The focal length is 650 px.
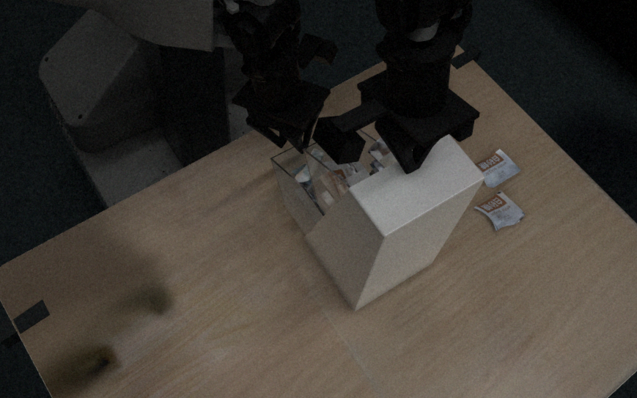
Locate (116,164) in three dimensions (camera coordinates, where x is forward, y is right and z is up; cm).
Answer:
(149.0, -46.2, 7.9)

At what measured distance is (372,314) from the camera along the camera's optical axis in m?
0.86

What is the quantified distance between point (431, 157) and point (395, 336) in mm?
278

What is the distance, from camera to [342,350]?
839 millimetres

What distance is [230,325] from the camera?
844 millimetres

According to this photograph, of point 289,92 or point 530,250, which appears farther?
point 530,250

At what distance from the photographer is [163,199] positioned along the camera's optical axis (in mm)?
922

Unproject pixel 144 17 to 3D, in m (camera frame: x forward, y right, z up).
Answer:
(0.665, -0.179, 0.186)

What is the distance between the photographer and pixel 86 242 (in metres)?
0.88

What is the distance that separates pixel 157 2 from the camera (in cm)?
64.0

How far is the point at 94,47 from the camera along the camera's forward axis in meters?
1.41

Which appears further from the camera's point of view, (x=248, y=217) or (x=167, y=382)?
(x=248, y=217)

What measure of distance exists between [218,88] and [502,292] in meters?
0.71

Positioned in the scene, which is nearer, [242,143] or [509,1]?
[242,143]

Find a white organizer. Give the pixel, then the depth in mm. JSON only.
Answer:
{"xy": [376, 258], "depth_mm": 696}

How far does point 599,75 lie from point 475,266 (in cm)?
140.9

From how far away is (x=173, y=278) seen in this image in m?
0.87

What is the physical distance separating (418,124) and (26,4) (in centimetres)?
180.8

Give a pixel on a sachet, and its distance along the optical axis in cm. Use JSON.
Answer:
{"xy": [501, 207], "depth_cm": 94.7}
